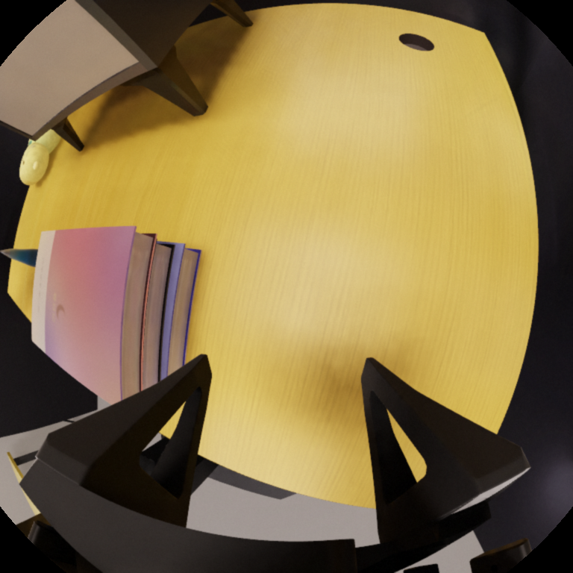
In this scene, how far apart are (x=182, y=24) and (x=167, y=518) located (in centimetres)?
40.5

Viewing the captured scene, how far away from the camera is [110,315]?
17.2 cm

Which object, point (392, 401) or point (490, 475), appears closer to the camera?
point (490, 475)

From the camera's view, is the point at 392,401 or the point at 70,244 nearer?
the point at 392,401

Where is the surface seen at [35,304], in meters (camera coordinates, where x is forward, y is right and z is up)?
(0.219, -0.349, -0.025)

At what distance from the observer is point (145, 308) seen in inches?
7.71

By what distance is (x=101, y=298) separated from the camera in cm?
17.7

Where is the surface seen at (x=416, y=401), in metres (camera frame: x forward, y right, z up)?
(0.062, 0.039, -0.034)

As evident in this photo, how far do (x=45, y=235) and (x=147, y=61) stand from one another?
258 mm

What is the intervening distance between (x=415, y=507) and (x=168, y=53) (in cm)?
42.6

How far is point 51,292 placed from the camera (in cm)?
20.5

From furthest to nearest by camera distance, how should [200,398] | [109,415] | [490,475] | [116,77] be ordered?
[116,77] > [200,398] > [109,415] > [490,475]

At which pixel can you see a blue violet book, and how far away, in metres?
(174, 358), 0.239 metres

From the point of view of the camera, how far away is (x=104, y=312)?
17.5 cm

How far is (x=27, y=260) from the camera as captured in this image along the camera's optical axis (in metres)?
0.288

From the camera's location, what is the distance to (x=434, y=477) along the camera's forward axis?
0.040m

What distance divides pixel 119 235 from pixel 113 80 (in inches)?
8.13

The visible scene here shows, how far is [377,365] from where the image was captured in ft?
0.300
